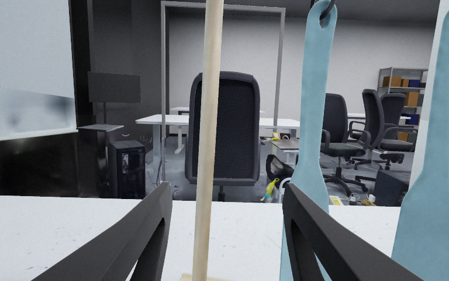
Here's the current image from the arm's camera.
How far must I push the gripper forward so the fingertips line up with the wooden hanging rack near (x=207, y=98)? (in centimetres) 13.3 centimetres.
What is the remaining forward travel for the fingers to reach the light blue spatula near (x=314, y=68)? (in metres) 0.117 metres.
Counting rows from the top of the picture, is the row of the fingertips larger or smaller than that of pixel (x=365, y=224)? Smaller.
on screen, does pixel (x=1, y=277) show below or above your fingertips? Below.
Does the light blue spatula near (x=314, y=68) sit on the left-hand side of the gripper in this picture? No.
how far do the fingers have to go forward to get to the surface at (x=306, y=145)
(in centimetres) 9.0 centimetres.
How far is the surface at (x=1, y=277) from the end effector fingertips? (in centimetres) 37.9 centimetres.
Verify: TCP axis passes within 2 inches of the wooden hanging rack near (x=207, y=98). Yes.
